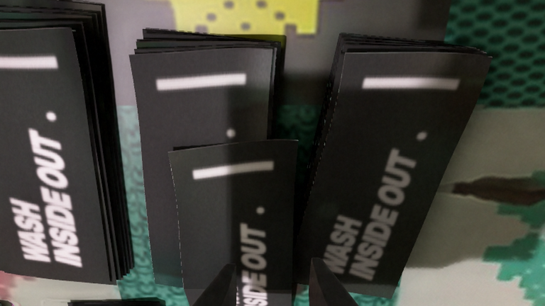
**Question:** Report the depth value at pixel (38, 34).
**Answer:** 0.096 m

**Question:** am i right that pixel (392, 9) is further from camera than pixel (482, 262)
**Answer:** nope

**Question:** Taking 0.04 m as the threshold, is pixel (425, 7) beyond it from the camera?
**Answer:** yep

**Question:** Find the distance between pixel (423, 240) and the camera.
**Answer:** 0.134 m

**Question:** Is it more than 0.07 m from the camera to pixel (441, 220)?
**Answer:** yep

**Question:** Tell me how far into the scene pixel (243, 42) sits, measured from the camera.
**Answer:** 0.099 m

